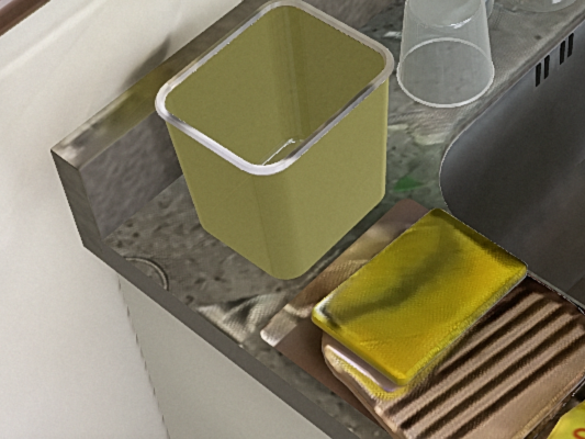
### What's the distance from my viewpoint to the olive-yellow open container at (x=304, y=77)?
35.9 inches

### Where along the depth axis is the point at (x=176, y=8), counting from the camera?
35.4 inches

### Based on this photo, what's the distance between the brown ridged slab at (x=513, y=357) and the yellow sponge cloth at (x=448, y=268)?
2.8 inches

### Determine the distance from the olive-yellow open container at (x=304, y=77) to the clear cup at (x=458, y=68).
4.4 inches

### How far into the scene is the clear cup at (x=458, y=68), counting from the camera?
37.1 inches

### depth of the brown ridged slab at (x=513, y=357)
31.0 inches

